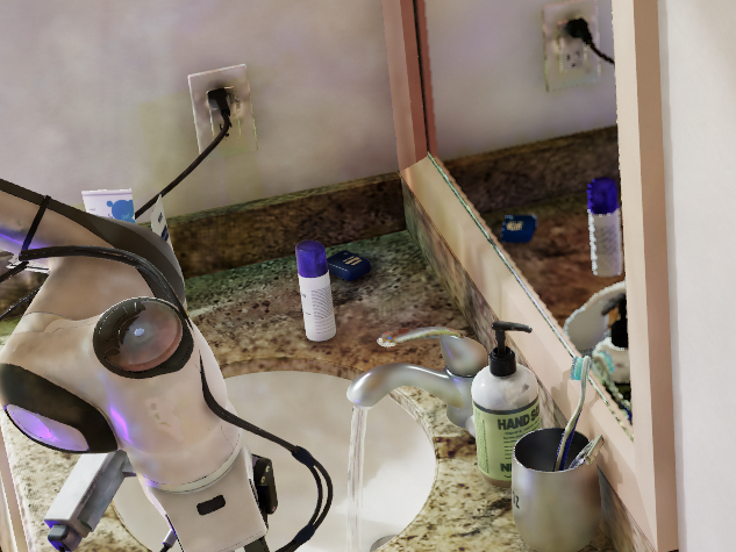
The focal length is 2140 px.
<question>If I'm looking through this camera, how far away is the surface at 600,441?</question>
<answer>2.05 m</answer>
<question>does the small white bottle located at 320,302 exceed 1.2 m in distance from the camera
(yes/no)</question>
<answer>yes</answer>
<question>Need the closer of the silver faucet located at 463,415 and the surface at 592,13 to the camera.</question>
<answer>the surface at 592,13</answer>
<question>Find which of the surface at 336,269 and the faucet handle located at 459,350 lies farther from the camera.</question>
<answer>the surface at 336,269</answer>
<question>Is the surface at 238,291 further away from the camera than the surface at 569,335? (yes/no)</question>
<answer>yes</answer>
